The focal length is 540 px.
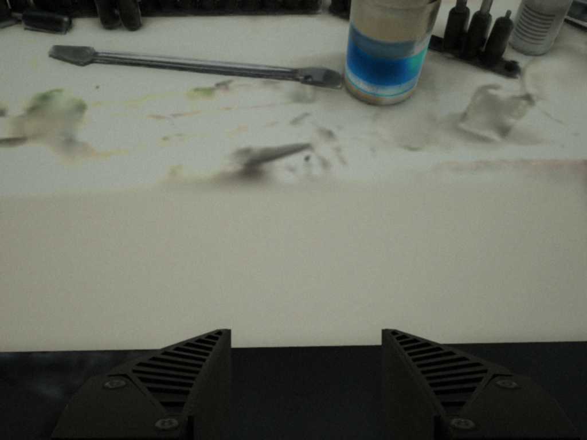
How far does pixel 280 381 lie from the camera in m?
0.216

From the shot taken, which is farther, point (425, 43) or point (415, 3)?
point (425, 43)

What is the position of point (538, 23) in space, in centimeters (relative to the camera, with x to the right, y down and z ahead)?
(14.5, -11.6, 31.7)

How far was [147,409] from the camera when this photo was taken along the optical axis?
113 millimetres

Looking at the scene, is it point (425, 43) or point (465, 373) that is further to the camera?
point (425, 43)

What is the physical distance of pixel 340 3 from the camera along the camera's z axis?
34.8cm

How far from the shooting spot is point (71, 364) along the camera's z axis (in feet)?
0.718

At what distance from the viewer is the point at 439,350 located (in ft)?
0.509

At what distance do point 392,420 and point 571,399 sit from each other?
0.100 m

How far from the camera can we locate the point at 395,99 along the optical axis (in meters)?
0.306

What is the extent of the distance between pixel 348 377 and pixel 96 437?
0.133m

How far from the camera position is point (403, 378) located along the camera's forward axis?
14.2 centimetres

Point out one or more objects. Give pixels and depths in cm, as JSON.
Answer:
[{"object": "silver double ended spudger", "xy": [310, 74], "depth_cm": 31.9}]

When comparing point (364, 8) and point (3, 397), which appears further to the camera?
point (364, 8)

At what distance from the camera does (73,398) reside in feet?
0.390

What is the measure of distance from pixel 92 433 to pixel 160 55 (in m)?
0.267

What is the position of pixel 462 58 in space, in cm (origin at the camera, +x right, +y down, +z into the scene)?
(10.4, -9.9, 32.9)

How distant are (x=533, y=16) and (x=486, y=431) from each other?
286 mm
